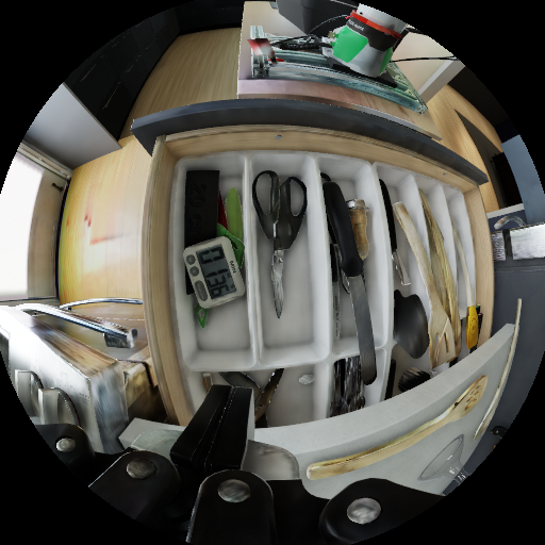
Who's farther from the camera here, the green utensil near (233, 221) or the wooden utensil near (334, 471)?
green utensil
In the real world, how wide is the small gadget near (220, 282), in metres? Just the number.
0.062
Distance from the drawer near (403, 143) to the black handled knife near (361, 304), in metres? Just the number.
0.248
